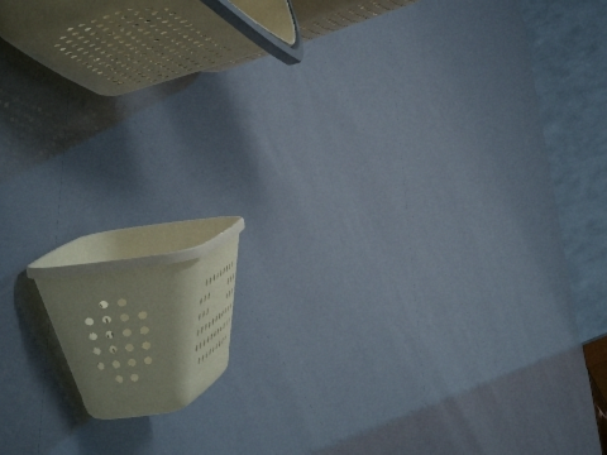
The z-distance from the camera to the small cream basket located at (158, 267) is 7 feet.
distance from pixel (238, 442) to pixel (71, 236) is roughly 1 foot
The small cream basket located at (158, 267) and pixel (302, 297) are 3 feet apart.
Between pixel (238, 442) and pixel (166, 292), the one lying at greater depth is pixel (238, 442).
